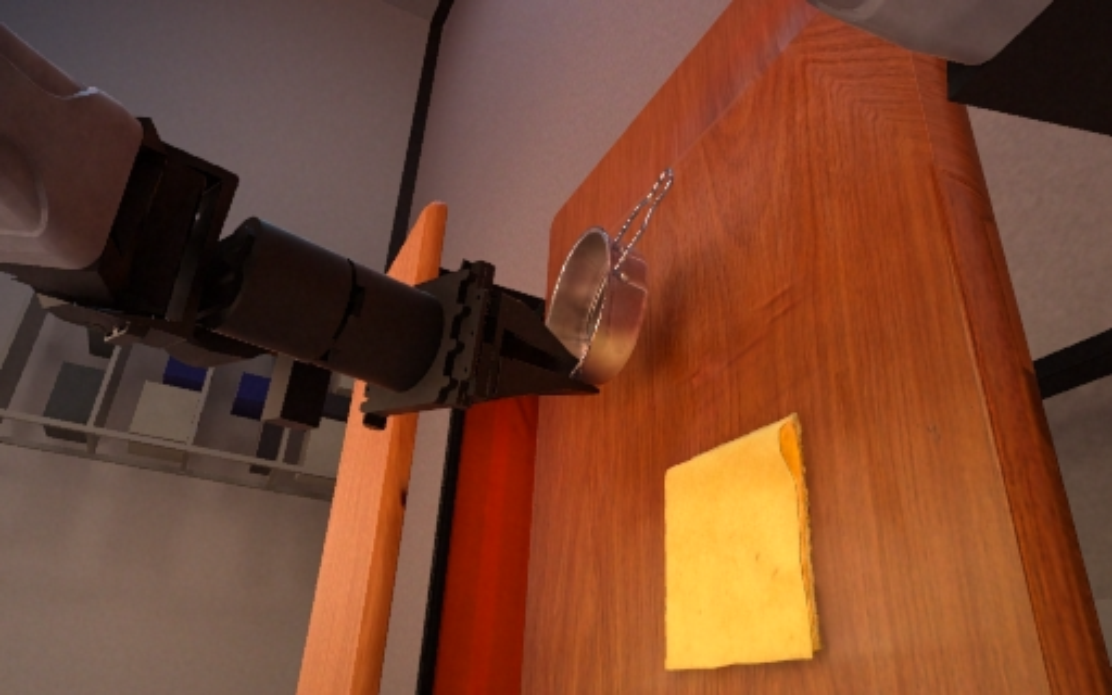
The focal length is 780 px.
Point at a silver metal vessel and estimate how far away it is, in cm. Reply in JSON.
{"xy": [604, 324], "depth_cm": 42.9}
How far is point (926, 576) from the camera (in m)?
0.28
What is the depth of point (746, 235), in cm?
43.4
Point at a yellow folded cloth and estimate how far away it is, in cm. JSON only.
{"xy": [739, 535], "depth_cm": 36.5}
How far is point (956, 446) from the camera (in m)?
0.28
